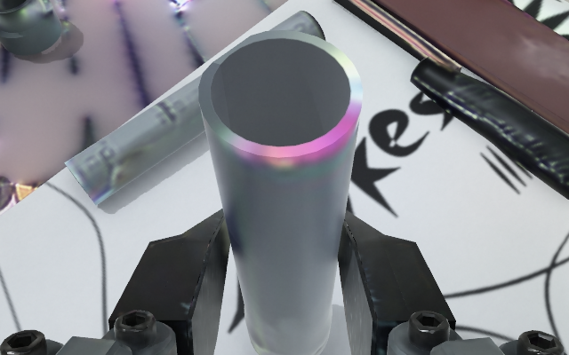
The lateral correction needed for the black wrapped rod is to the right.
Moving straight along its axis, the tool tip reaches the level of the black wrapped rod after 3.6 inches.
